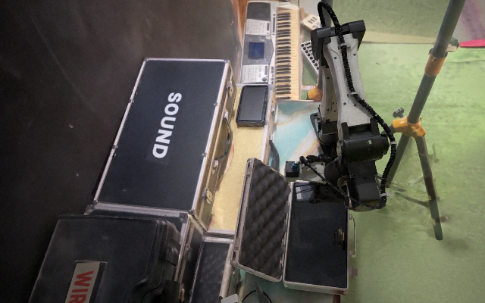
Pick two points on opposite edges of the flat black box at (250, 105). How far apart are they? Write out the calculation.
Actual size: about 9.2 cm
Opposite edges: (238, 104), (268, 108)
Apparent size = sqrt((268 - 238)^2 + (108 - 104)^2) = 30 px
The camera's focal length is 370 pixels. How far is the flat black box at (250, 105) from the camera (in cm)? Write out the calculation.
Distance = focal length * actual size / apparent size = 370 * 9.2 / 30 = 113.5 cm
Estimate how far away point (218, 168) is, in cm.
100.1
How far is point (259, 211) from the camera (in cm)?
86.0
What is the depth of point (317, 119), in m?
0.99
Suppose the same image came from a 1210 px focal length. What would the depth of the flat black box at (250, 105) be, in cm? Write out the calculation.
Distance = focal length * actual size / apparent size = 1210 * 9.2 / 30 = 371.1 cm
